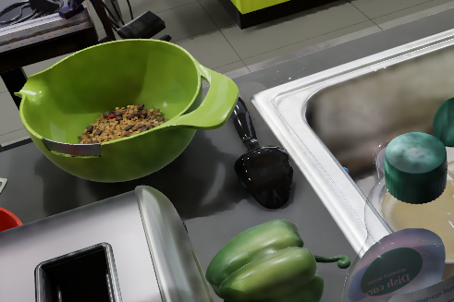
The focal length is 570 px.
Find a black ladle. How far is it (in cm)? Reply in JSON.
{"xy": [262, 181], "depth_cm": 56.6}
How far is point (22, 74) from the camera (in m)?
1.752
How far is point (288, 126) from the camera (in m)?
0.648
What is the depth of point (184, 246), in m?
0.287
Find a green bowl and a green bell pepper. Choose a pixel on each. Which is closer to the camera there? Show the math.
Green bowl: at (79, 84), depth ≈ 66.2 cm
Green bell pepper: at (263, 275), depth ≈ 41.8 cm
Depths: 41.8 < 66.2
Closer to the camera: green bell pepper
